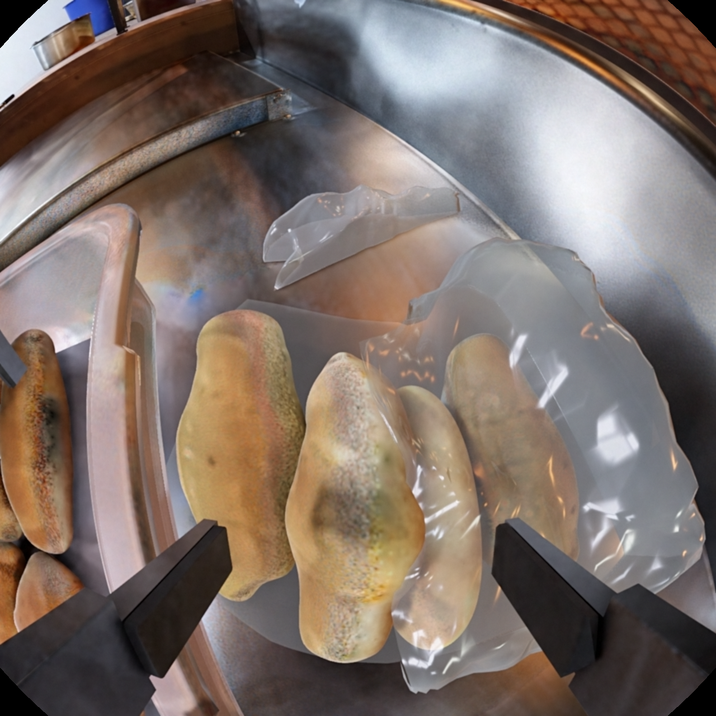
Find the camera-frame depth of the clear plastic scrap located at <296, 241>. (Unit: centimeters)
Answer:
Somewhere near 20 centimeters.
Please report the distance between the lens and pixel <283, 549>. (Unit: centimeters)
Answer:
The depth is 13 centimeters.
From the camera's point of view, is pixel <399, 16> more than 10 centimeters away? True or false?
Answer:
True
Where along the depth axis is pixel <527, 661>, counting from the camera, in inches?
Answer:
5 inches.
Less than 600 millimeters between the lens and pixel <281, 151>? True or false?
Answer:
True
